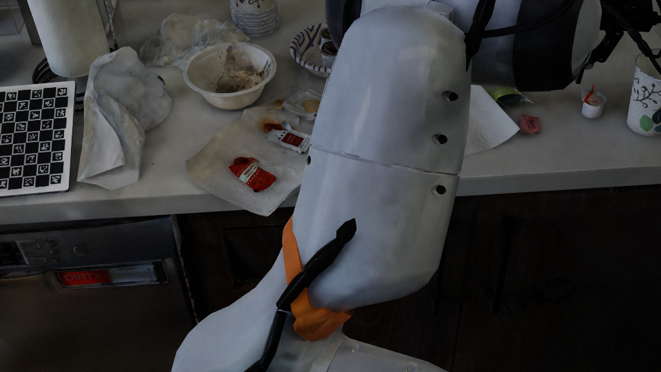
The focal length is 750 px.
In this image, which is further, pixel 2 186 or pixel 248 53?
pixel 248 53

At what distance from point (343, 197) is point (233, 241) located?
2.452 feet

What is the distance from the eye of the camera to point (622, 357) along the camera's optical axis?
150.8 centimetres

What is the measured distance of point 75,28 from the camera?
3.954 feet

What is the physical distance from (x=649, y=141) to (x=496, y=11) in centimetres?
73.7

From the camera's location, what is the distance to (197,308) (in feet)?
4.427

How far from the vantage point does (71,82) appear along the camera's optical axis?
120.5 cm

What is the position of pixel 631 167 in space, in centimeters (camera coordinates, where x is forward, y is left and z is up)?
(112.5, -45.3, 2.8)

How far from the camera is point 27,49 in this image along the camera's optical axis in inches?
55.32

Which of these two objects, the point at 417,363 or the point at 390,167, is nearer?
the point at 390,167

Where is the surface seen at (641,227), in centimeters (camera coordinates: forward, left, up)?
(123.7, -51.5, -6.8)

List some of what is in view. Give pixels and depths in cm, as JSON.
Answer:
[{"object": "white bowl", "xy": [199, 72], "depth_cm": 127.7}, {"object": "white paper", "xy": [121, 128], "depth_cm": 115.4}, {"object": "red sauce packet", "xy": [253, 178], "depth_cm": 112.0}]

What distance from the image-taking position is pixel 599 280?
1330 mm

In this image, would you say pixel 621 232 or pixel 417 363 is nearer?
pixel 417 363

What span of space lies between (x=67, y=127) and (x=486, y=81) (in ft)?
2.600

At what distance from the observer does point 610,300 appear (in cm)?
137.3

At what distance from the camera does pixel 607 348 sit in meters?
1.482

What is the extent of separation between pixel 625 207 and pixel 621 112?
0.156 meters
